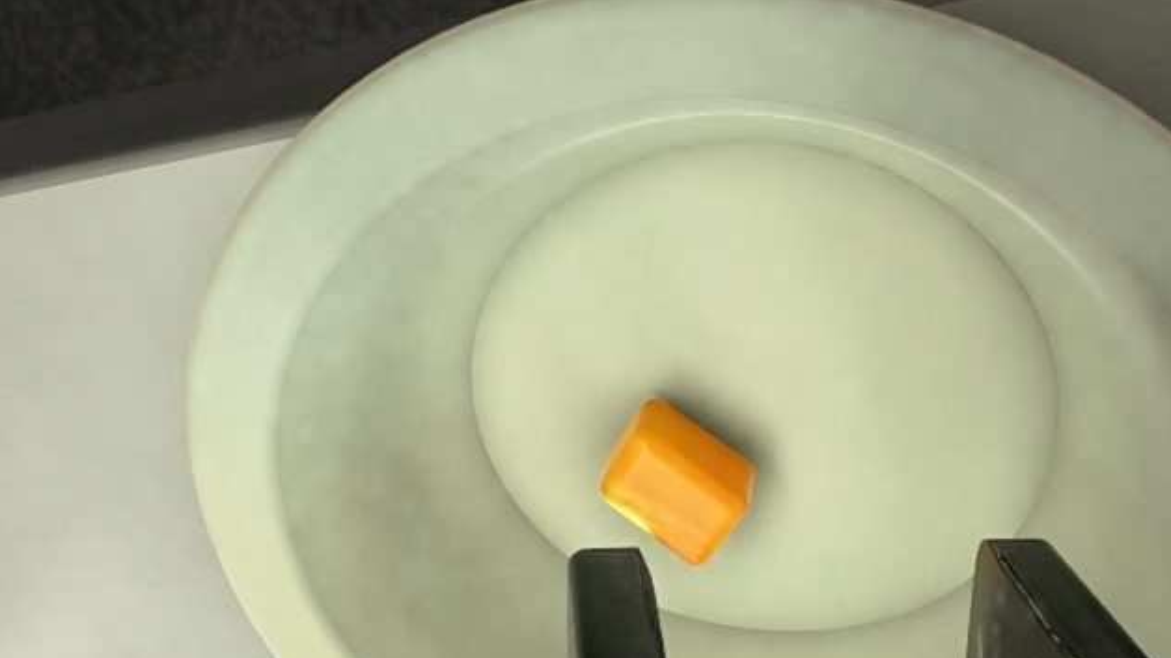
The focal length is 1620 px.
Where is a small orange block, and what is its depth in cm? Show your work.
Pixel: (675, 509)
Opposite edges: (618, 441), (736, 525)
Size in the image = sqrt((736 - 618)^2 + (525 - 441)^2) = 145 px
Real size ≈ 2.2 cm
Depth = focal length * real size / size in the image = 1620 * 2.2 / 145 = 24.6 cm
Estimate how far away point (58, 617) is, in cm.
31.9
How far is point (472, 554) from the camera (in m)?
0.270
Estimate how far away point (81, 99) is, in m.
1.109
